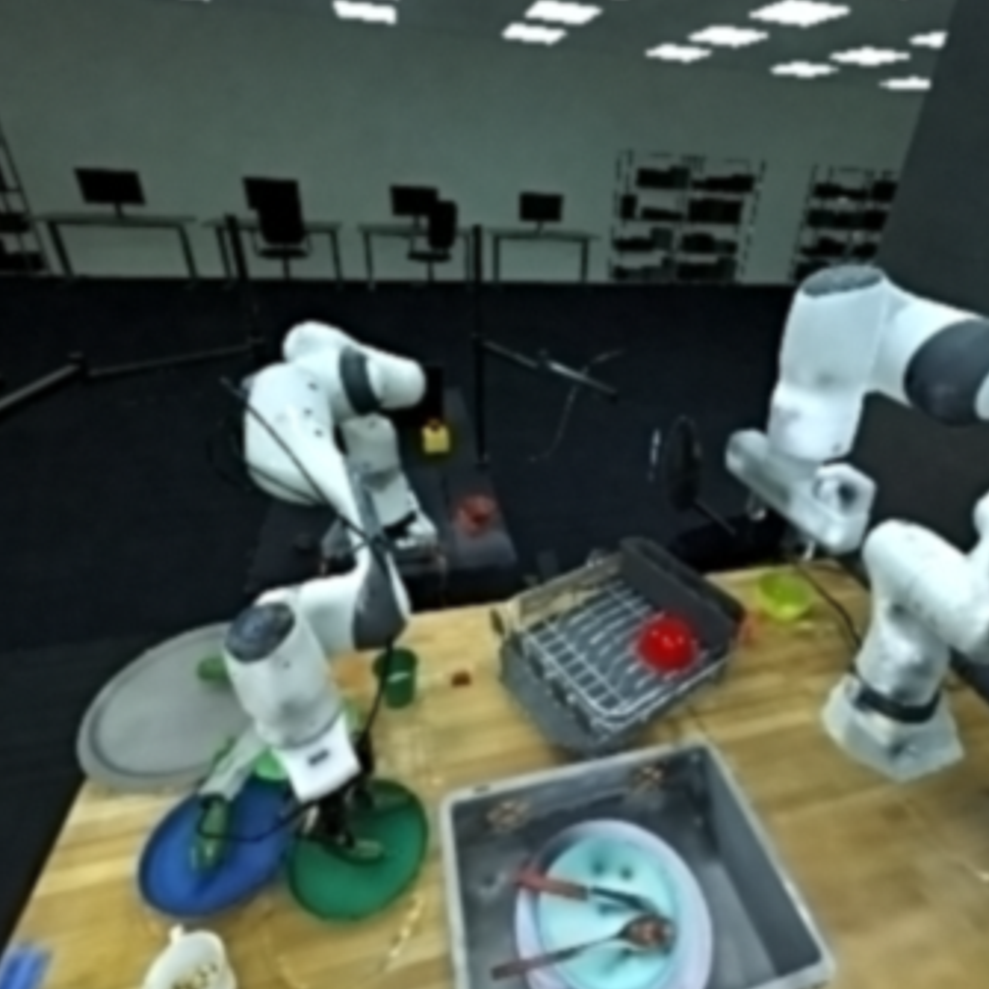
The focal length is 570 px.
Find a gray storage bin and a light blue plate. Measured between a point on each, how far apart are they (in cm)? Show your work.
Gray storage bin: pixel (766, 943), depth: about 70.2 cm
Light blue plate: pixel (618, 969), depth: about 67.6 cm
Difference in the image plane: about 18.6 cm
Depth difference = 70.2 - 67.6 = 2.6 cm
Straight-line distance = sqrt(difference in the image plane^2 + depth difference^2) = sqrt(18.6^2 + 2.6^2) = 18.8 cm
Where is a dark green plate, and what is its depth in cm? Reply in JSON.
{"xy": [376, 890], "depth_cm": 73.9}
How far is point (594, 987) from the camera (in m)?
0.656
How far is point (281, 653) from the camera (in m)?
0.561
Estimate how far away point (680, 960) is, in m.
0.689
